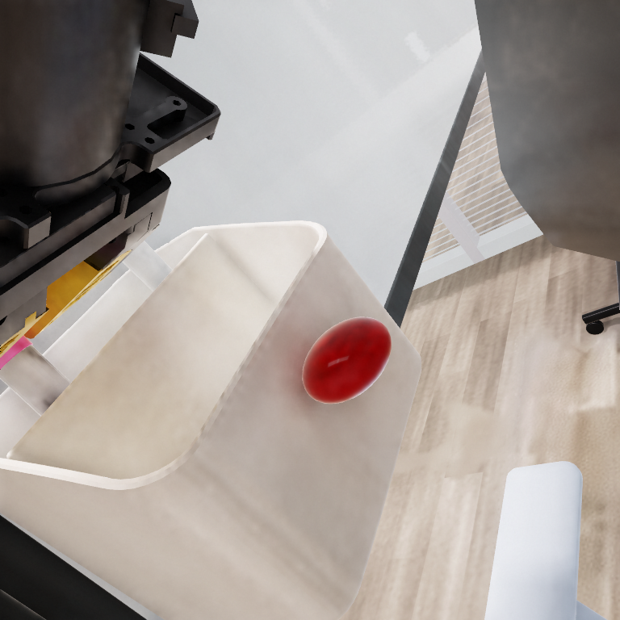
Need depth of the red ovoid at column 351, row 374 from the camera. (in centimeters)
Answer: 15.6 centimetres.
Is point column 295, row 89 set back farther from the camera than point column 193, row 563? True or false?
Answer: True.
Depth to point column 337, row 538, please. (in centimeters)
Answer: 16.3 centimetres.
